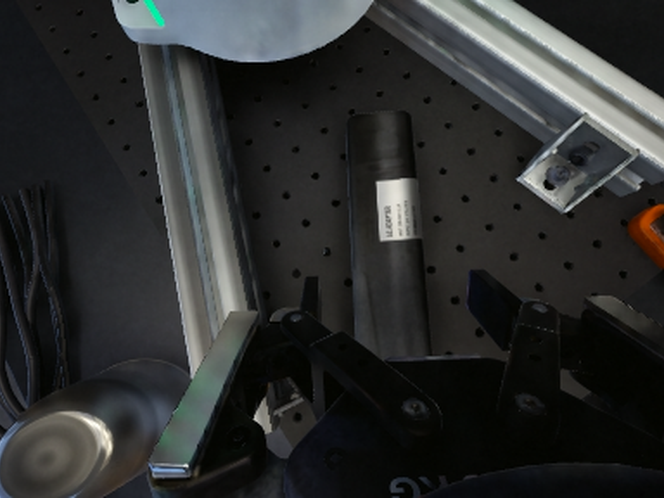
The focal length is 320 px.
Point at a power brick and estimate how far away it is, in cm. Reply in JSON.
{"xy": [383, 137], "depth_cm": 20.3}
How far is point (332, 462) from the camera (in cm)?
6.7
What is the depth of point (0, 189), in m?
0.247
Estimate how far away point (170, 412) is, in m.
0.189
